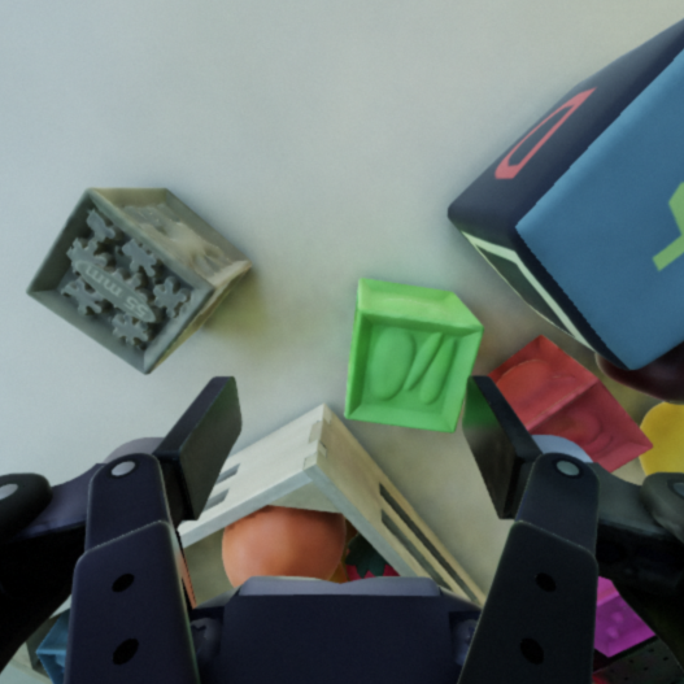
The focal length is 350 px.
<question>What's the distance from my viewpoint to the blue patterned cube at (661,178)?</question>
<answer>8.9 cm.</answer>
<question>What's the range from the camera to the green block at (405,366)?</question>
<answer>15.2 cm.</answer>
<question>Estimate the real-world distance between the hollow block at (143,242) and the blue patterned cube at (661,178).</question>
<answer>16.9 cm.</answer>
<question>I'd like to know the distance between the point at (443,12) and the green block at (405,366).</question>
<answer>15.2 cm.</answer>
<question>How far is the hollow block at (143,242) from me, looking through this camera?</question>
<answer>13.6 cm.</answer>
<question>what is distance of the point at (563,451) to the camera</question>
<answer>7.9 cm.</answer>
